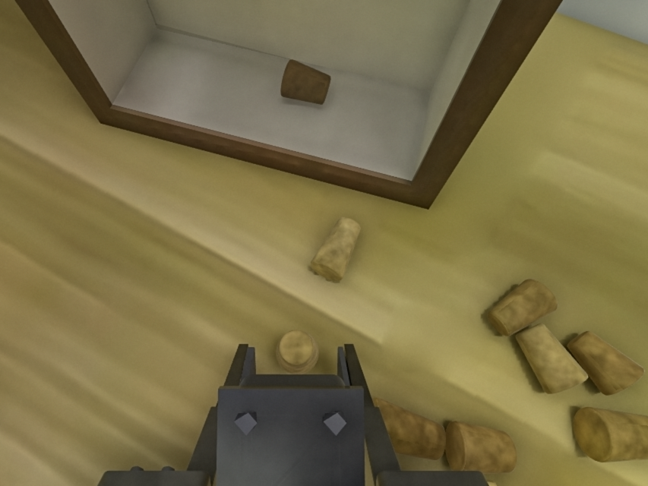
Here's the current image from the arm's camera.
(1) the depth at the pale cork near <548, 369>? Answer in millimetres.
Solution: ~196 mm
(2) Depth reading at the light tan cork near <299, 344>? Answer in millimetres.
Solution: ~172 mm
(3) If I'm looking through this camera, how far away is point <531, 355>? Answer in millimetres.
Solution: ~202 mm
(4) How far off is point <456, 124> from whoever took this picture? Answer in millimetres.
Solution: ~174 mm
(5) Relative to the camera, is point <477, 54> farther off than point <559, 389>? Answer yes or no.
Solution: No
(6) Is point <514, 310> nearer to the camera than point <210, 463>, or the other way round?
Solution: Point <210, 463>
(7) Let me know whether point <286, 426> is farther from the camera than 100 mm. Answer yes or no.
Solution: No
